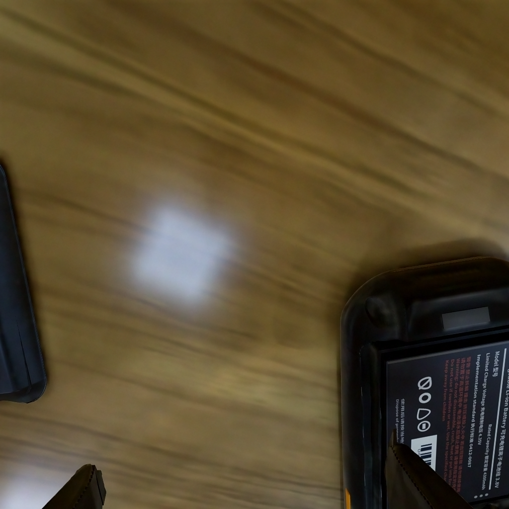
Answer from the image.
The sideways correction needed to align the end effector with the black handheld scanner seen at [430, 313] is 2 inches right.
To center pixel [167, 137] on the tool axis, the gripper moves 1 inch left and 3 inches up.
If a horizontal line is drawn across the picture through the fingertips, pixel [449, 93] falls above it.
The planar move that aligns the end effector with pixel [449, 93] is 3 inches right and 3 inches up.
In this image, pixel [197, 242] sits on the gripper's left.
